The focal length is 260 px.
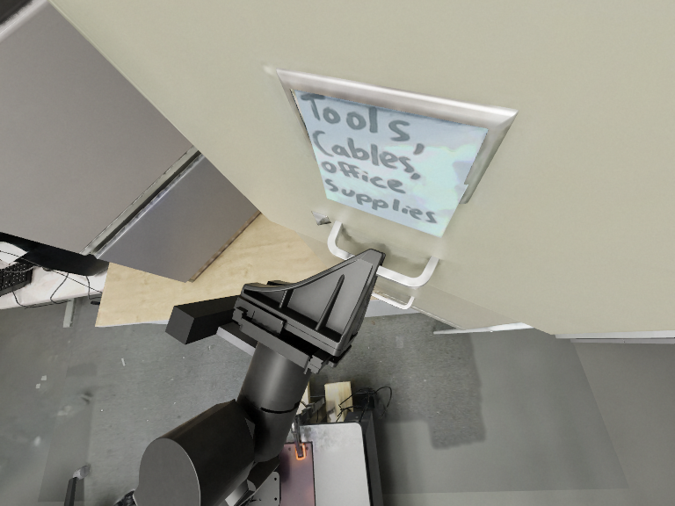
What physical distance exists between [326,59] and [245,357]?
5.984 feet

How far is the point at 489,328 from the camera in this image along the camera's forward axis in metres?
0.657

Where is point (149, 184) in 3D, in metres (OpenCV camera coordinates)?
(-0.405, -0.147, 0.559)

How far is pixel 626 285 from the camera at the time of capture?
0.416 feet

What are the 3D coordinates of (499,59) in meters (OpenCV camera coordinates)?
(0.040, -0.048, 0.064)

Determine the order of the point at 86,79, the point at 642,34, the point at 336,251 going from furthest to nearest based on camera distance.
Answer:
the point at 86,79 > the point at 336,251 > the point at 642,34

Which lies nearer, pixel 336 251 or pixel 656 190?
pixel 656 190

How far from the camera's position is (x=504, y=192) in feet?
0.347

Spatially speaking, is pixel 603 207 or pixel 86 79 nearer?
pixel 603 207

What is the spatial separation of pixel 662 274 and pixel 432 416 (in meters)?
1.559

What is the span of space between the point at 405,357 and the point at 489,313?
48.79 inches

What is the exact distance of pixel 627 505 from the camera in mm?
1125

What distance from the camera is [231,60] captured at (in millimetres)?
107

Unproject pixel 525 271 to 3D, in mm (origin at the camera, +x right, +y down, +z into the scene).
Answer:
(116, 11, 159)

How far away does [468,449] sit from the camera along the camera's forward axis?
129.0cm

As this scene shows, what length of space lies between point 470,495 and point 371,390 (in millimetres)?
629

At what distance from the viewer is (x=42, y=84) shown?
0.368 meters

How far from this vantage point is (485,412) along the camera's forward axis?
1323 mm

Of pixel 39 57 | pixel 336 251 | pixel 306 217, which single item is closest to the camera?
pixel 336 251

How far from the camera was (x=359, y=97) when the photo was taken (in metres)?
0.091

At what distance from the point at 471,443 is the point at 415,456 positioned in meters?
0.289

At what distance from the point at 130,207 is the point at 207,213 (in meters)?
0.181

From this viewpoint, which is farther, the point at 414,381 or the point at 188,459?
the point at 414,381
